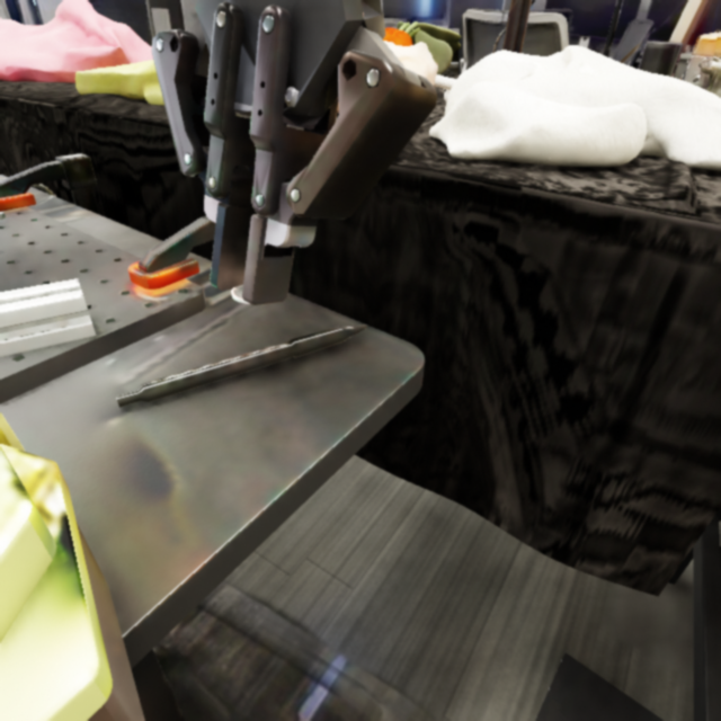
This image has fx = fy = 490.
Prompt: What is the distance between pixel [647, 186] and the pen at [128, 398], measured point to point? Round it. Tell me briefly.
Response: Roughly 34 centimeters.

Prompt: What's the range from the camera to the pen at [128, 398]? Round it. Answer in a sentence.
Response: It's roughly 24 centimeters from the lens.

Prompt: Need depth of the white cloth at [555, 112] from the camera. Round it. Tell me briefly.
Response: 35 centimeters from the camera.

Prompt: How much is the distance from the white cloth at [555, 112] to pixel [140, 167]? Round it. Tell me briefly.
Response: Roughly 38 centimeters in a straight line.

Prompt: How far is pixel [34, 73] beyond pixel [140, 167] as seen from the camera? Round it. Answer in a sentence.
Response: My estimate is 14 centimeters.

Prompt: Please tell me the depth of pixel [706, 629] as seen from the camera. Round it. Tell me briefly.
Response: About 75 centimeters.

